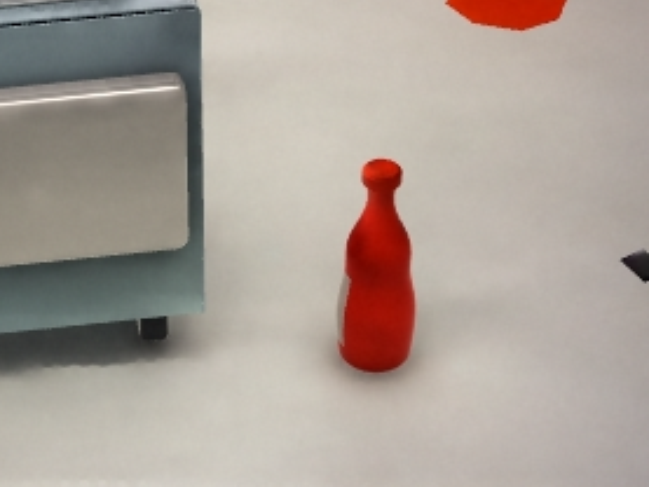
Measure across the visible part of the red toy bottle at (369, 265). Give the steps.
Physical span ≈ 3.1 cm
Edge pixels: (344, 265), (409, 265)
Apparent span = 409 - 344 = 65 px
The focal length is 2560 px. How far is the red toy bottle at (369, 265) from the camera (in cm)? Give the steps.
Distance = focal length * physical span / apparent span = 2560 * 3.1 / 65 = 122.1 cm
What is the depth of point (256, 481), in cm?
119.2
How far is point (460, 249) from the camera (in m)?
1.336
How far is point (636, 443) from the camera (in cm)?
120.4
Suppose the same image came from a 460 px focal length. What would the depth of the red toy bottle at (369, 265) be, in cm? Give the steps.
Distance = focal length * physical span / apparent span = 460 * 3.1 / 65 = 21.9 cm
